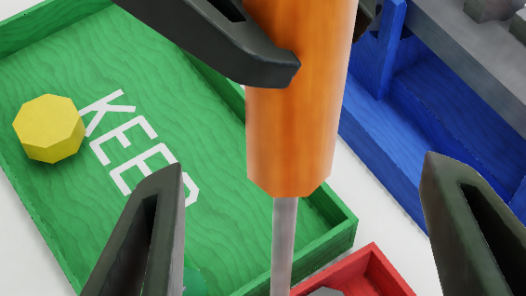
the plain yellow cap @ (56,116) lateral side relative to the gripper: left
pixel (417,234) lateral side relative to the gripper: right
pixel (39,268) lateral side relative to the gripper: left
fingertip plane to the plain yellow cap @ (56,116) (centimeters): 25.5
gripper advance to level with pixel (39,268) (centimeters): 18.4
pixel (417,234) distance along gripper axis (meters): 0.196
